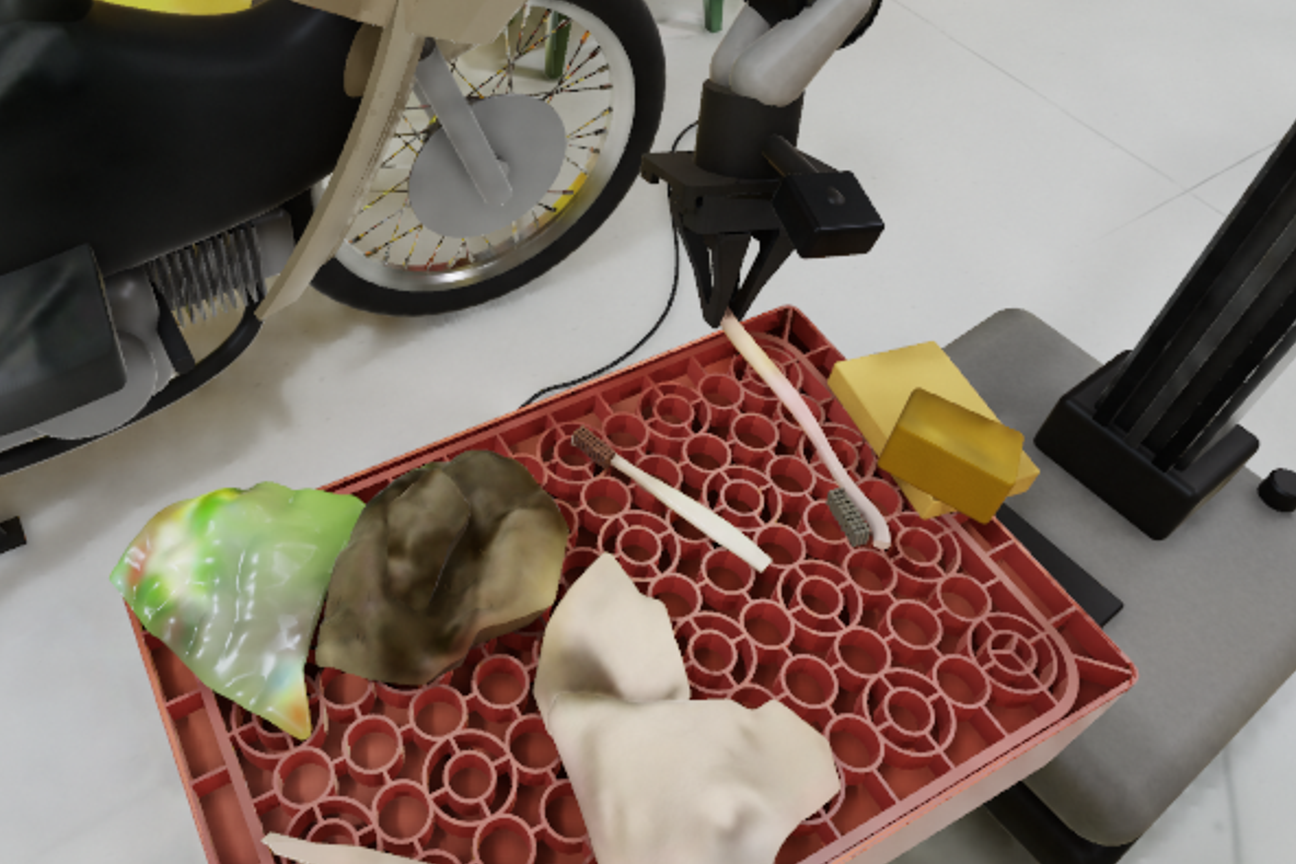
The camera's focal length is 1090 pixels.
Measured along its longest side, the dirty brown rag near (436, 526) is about 13.8 centimeters.
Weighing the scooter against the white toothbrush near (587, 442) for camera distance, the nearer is the white toothbrush.
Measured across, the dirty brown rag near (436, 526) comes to 9.6 centimeters.
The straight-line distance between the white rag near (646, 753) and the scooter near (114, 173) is 78.7 centimeters.
